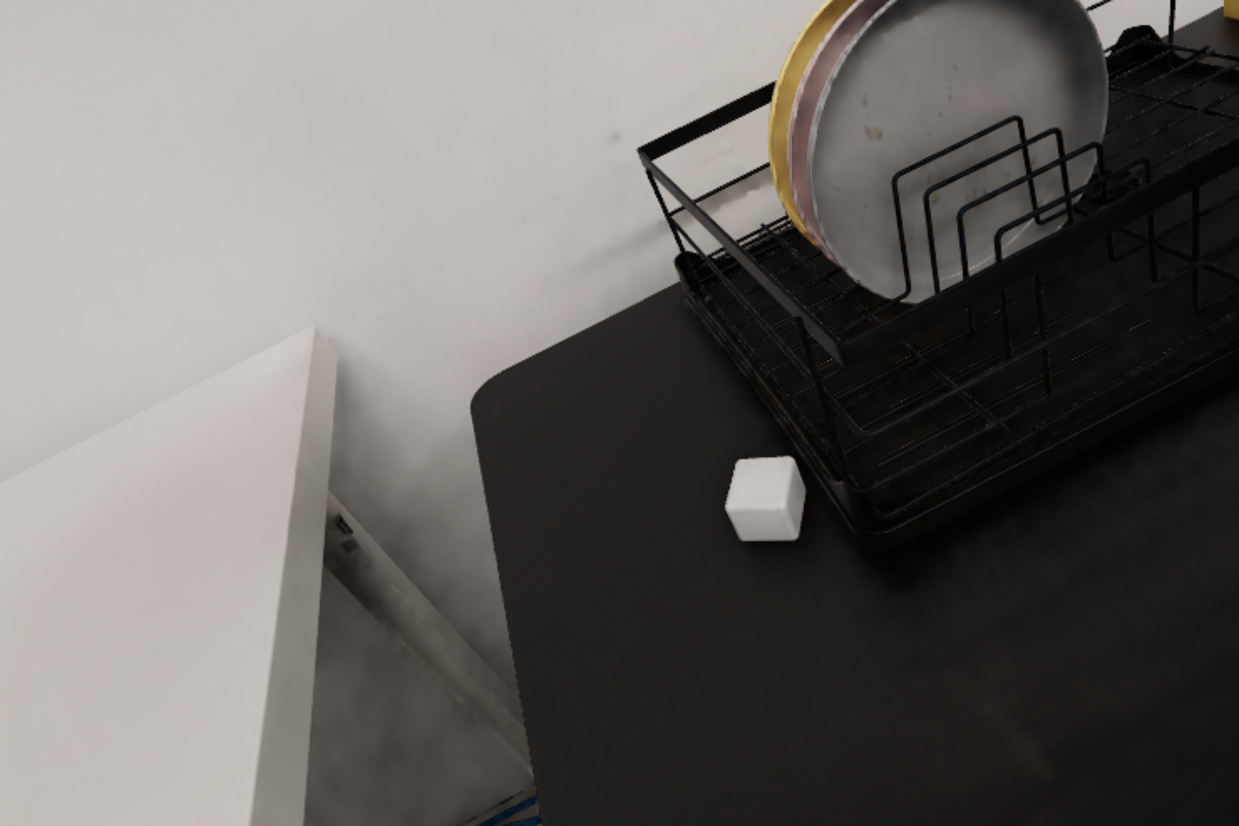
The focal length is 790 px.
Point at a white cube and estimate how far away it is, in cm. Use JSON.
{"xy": [754, 486], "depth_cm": 39.5}
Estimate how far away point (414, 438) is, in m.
0.69
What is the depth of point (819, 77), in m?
0.44
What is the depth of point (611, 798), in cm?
32.8
